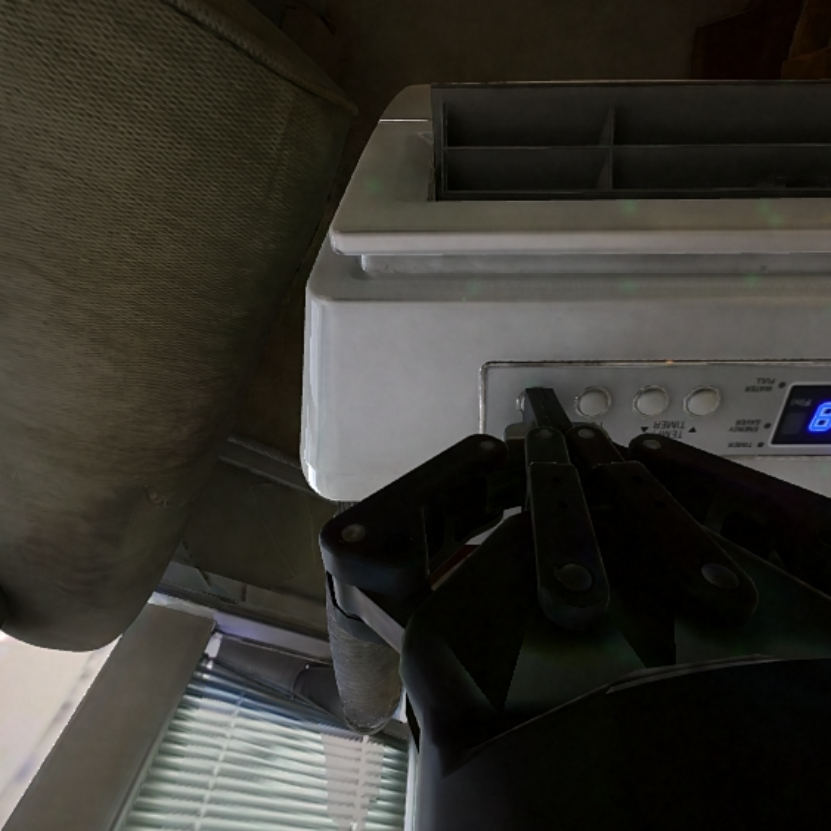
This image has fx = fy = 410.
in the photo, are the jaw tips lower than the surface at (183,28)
Yes.

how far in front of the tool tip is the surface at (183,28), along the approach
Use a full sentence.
Along the tool axis, the surface at (183,28) sits beyond the tool tip by 11.4 cm.

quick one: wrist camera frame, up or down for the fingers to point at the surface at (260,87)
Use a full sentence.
Judging by the wrist camera, the tool tip reaches alignment with the surface at (260,87) by moving up.

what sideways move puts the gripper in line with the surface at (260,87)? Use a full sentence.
The lateral offset of the surface at (260,87) from the gripper fingertips is 14.5 cm to the left.

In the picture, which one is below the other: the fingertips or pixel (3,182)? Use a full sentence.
In the picture, the fingertips are below pixel (3,182).

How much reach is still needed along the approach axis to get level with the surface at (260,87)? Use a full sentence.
Counting only the direction the gripper points, the surface at (260,87) is ahead of the jaw tips by 13.1 cm.

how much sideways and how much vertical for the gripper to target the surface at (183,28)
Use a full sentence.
Aligning the claw with the surface at (183,28) in the end effector's frame takes 17.3 cm to the left and 15.9 cm up.

